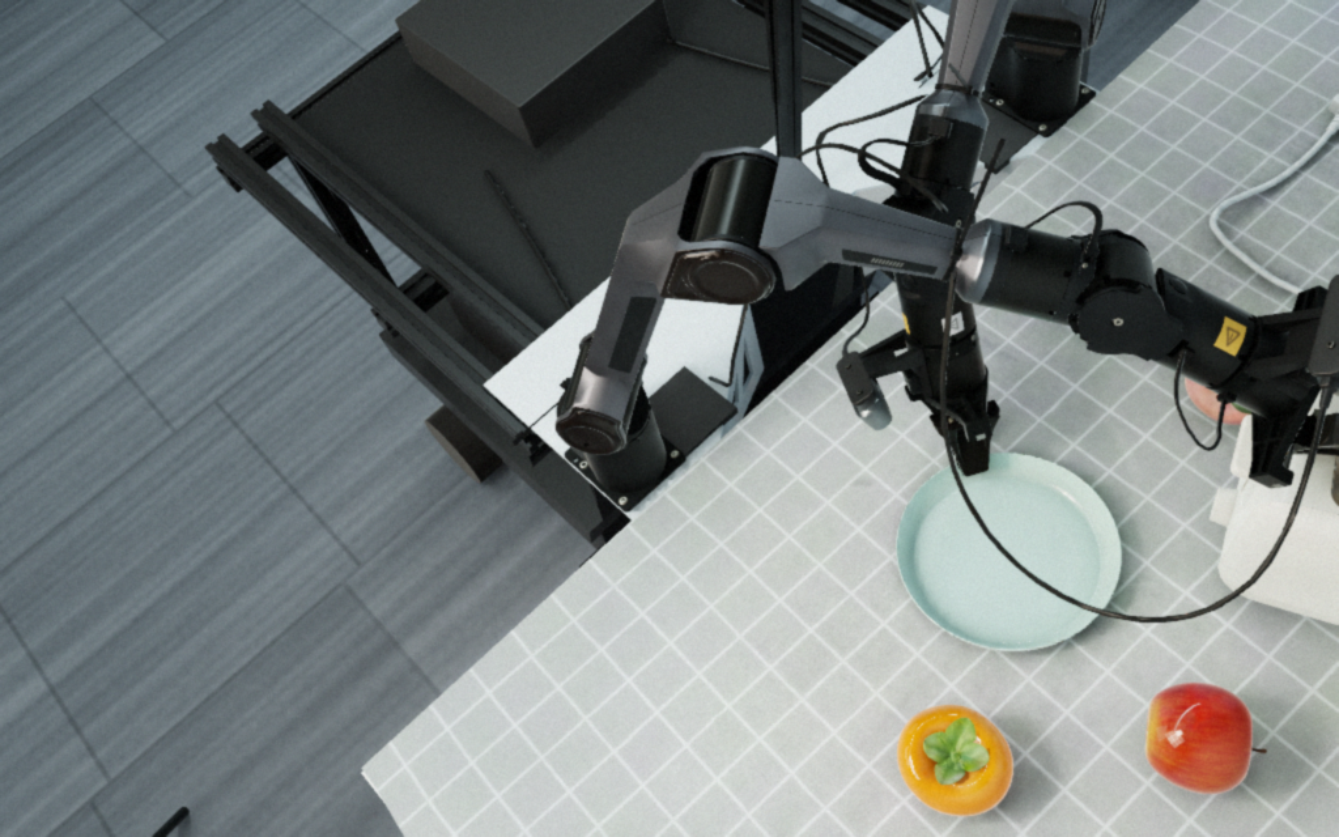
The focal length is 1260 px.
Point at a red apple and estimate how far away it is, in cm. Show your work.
Location: (1184, 729)
Opposite edges: (1206, 682), (1206, 793)
Apparent size = 793 - 682 = 111 px
True size ~ 7.9 cm
Distance from the camera = focal length * true size / apparent size = 1260 * 7.9 / 111 = 89.7 cm
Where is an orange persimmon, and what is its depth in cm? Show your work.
Location: (966, 770)
Opposite edges: (897, 760), (1013, 760)
Apparent size = 1013 - 897 = 116 px
True size ~ 8.6 cm
Distance from the camera = focal length * true size / apparent size = 1260 * 8.6 / 116 = 93.4 cm
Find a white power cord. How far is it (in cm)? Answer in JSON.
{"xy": [1283, 175], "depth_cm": 122.4}
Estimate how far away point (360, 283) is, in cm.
141.1
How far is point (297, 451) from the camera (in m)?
2.239
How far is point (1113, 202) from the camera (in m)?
1.257
